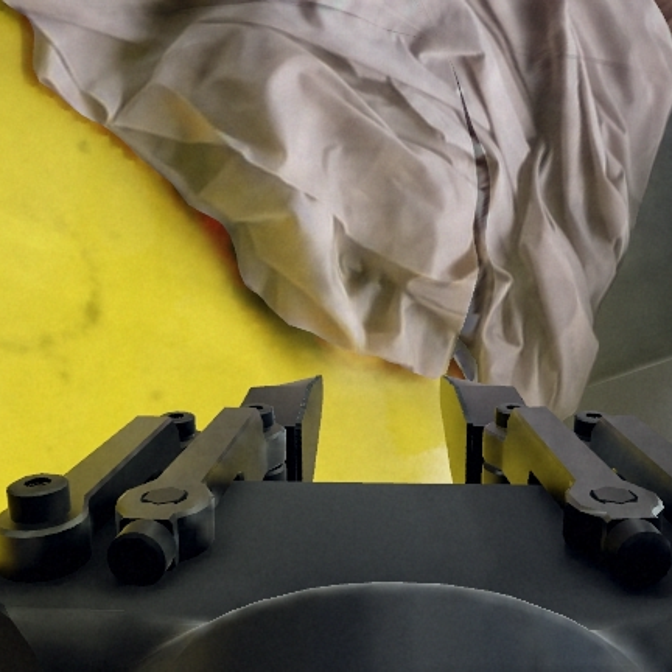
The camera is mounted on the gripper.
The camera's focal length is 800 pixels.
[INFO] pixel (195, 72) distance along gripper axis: 16cm
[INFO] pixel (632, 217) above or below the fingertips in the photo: above
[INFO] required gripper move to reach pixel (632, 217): right 16cm, up 2cm, forward 30cm
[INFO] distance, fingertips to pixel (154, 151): 19cm
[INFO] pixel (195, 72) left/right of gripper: left
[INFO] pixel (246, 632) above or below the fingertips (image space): below
